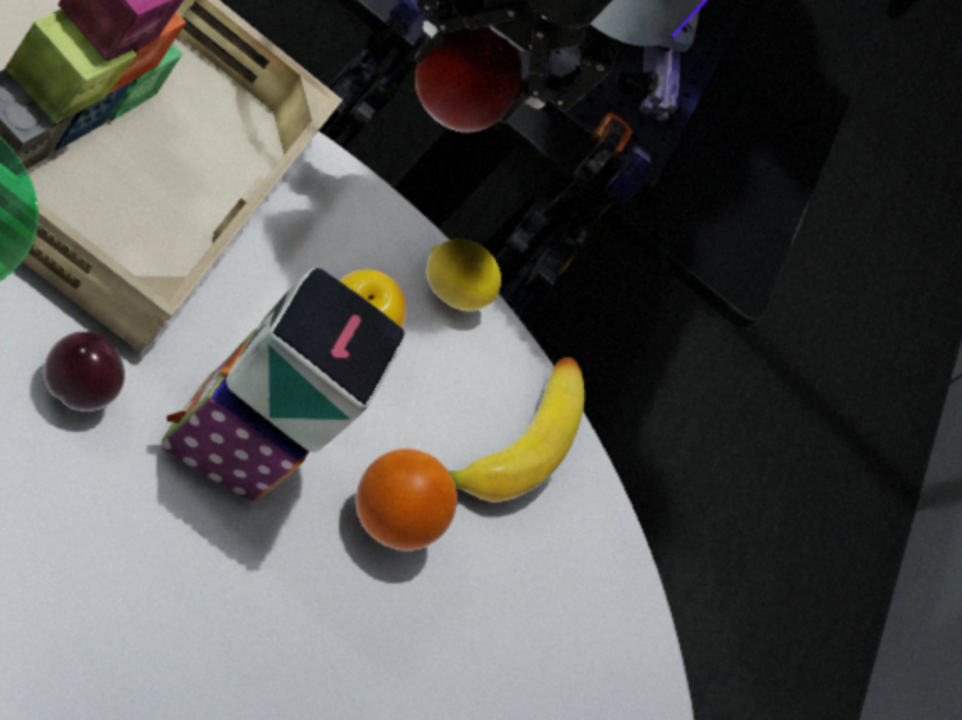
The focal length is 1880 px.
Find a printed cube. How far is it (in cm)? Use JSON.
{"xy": [321, 358], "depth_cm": 118.4}
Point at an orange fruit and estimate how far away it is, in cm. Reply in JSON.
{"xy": [392, 494], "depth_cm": 129.0}
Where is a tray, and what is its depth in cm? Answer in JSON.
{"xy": [232, 127], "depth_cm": 146.4}
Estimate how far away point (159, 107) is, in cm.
143.4
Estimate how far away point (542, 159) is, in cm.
163.6
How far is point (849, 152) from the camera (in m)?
3.250
